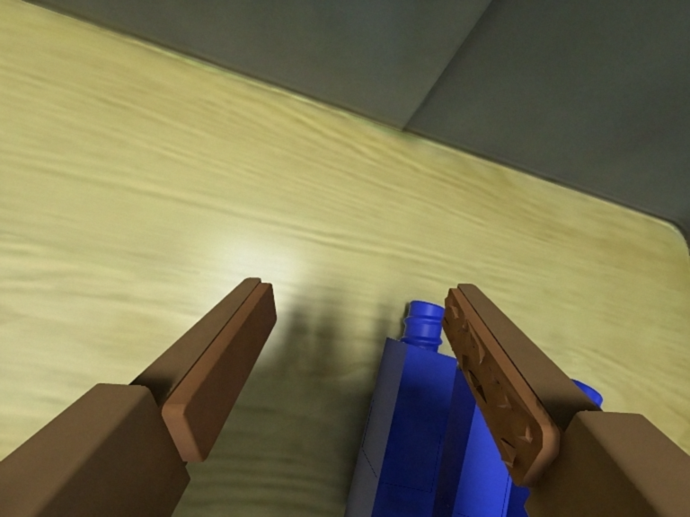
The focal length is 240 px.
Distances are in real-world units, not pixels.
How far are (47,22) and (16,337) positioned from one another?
0.179m

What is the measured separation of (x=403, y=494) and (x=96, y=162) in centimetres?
23.2

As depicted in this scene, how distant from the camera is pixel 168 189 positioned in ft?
0.463

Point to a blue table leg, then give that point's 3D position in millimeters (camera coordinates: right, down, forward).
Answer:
(393, 485), at (22, 104, 111)

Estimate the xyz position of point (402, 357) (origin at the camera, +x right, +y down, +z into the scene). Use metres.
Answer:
(0.030, 0.051, 0.126)

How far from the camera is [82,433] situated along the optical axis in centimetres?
2.5

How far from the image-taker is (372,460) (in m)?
0.122

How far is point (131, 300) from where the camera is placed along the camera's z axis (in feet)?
0.418

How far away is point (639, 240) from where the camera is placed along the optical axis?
0.720 feet

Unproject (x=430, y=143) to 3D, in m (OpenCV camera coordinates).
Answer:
(0.066, -0.089, 0.189)

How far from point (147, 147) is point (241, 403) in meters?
0.155

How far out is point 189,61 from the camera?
15.8cm

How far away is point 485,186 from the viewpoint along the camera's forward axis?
0.193 metres

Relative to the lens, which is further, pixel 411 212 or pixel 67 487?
pixel 411 212

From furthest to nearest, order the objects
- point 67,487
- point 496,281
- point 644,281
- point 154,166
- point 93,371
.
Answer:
point 644,281 > point 496,281 > point 154,166 > point 93,371 > point 67,487

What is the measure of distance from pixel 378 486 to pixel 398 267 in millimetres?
112

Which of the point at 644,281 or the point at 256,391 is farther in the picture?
the point at 644,281

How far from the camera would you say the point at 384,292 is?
6.24 inches
